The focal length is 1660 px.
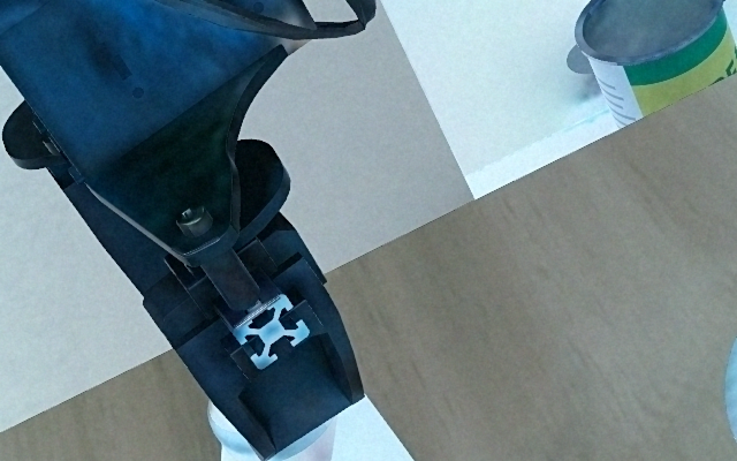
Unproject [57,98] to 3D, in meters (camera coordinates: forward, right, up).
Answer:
(0.274, -0.052, 0.022)

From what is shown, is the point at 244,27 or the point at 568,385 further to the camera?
the point at 568,385

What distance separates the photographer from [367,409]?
35.5 cm

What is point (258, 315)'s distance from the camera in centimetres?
27.1

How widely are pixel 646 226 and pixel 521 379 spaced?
0.056 meters

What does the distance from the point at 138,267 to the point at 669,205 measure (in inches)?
6.26

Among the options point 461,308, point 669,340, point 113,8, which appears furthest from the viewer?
point 461,308

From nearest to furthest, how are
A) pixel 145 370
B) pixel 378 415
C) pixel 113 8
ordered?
pixel 113 8 → pixel 378 415 → pixel 145 370

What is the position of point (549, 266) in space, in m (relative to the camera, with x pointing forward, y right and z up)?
(0.437, 0.048, -0.010)

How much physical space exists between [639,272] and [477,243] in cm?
5.2

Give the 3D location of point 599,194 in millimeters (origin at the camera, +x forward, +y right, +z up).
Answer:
(450, 63, 10)

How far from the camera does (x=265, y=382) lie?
0.302 metres

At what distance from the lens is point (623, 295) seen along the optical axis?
1.373 feet

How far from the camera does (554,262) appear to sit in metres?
0.438

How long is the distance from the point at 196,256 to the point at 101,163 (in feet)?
0.118

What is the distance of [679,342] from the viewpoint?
15.72 inches

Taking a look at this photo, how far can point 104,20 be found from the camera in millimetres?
271

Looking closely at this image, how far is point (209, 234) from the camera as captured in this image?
258 mm

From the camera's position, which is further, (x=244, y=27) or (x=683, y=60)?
(x=683, y=60)

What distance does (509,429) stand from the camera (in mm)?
401

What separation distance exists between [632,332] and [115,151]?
17.0cm

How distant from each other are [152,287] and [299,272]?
2.5 cm

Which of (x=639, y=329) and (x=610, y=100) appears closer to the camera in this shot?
(x=639, y=329)
